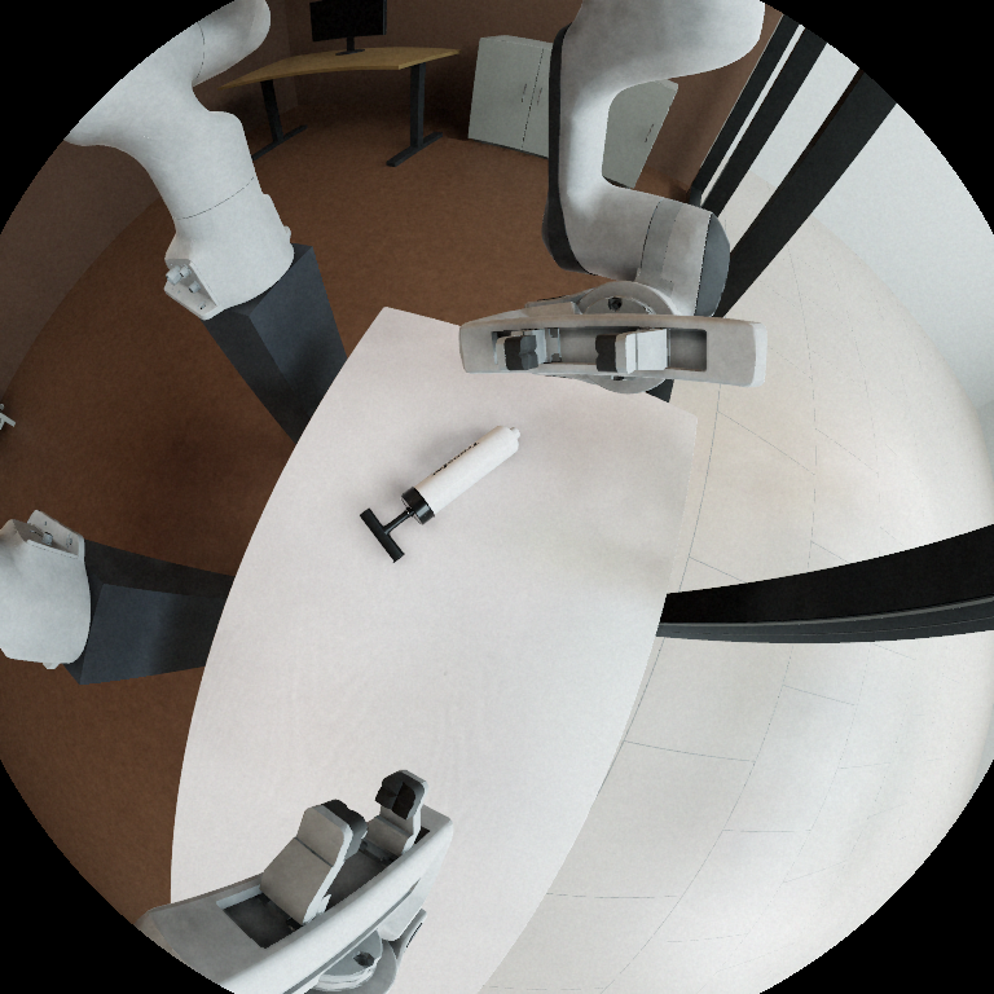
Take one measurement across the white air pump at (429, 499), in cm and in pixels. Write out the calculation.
Real size: about 17.8 cm
Edges: (376, 538), (518, 437)
Size in the image = sqrt((518 - 376)^2 + (538 - 437)^2) = 174 px
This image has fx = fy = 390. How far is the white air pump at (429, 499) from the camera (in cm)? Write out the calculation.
Depth = focal length * real size / size in the image = 390 * 17.8 / 174 = 39.9 cm
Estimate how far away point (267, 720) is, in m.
0.314
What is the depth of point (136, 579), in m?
0.345
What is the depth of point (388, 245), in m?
1.491
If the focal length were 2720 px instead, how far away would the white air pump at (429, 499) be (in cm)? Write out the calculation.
Depth = focal length * real size / size in the image = 2720 * 17.8 / 174 = 278.3 cm
